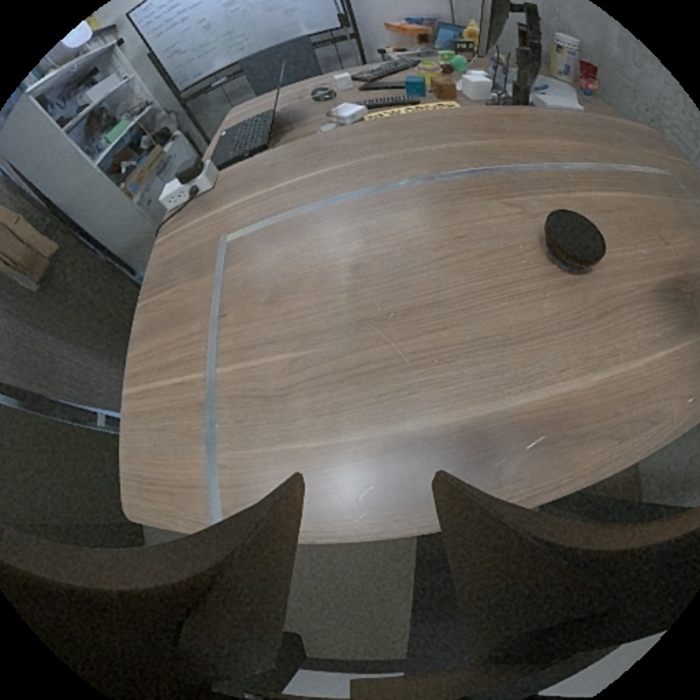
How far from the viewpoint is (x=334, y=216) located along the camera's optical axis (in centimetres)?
40.7

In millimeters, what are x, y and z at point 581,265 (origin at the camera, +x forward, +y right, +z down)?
(267, 282, -102)

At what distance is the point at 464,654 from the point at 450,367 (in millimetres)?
408

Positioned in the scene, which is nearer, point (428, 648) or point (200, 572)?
point (200, 572)

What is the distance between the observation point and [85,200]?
1004 millimetres

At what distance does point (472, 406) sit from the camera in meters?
0.275

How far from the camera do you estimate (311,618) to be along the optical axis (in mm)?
895

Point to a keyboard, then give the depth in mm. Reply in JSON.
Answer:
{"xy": [406, 64], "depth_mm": 707}

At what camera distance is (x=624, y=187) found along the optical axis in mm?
311

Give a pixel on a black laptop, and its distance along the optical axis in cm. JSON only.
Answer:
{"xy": [237, 140], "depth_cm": 68.6}

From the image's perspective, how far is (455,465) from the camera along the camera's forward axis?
0.259 meters

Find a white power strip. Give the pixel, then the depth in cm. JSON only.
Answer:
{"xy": [209, 172], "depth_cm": 51.9}

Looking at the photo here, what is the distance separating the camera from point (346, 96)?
0.688 meters

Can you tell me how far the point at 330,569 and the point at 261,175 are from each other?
4.444ft

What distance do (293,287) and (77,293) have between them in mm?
1676

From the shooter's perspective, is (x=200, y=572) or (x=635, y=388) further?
(x=635, y=388)

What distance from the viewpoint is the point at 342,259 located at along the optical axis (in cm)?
37.4

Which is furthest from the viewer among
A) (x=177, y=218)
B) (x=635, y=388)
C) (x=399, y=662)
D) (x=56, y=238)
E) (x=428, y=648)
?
(x=56, y=238)

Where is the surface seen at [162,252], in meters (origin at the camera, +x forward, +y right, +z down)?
(0.502, -0.395, -0.205)

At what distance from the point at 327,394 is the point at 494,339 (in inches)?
7.58
